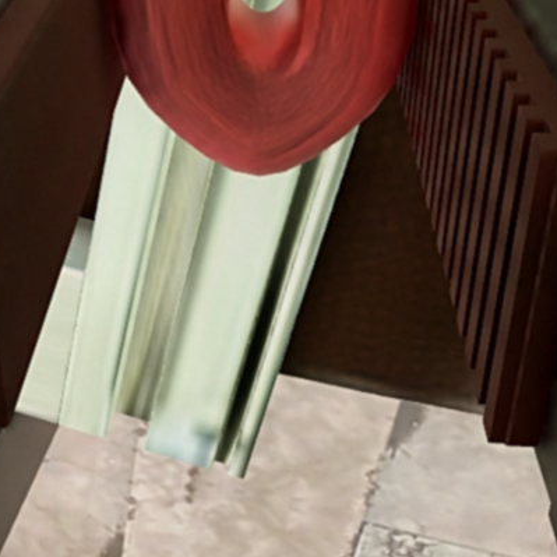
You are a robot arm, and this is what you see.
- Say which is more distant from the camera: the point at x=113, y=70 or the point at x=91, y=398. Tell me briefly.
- the point at x=91, y=398
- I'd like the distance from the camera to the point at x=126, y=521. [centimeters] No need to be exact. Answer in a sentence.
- It's about 147 cm away.
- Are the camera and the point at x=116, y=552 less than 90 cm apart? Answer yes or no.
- no
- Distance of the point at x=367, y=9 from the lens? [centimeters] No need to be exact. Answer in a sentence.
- I'd estimate 10 cm.
